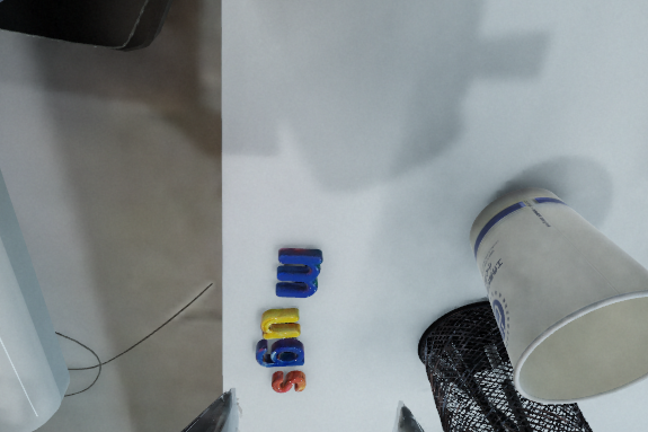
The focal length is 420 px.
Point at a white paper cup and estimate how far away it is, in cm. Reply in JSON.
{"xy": [604, 325], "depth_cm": 20.5}
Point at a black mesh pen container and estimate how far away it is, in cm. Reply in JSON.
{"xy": [467, 316], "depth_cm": 26.7}
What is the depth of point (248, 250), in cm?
22.4
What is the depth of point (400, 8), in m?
0.156
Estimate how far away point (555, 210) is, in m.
0.197
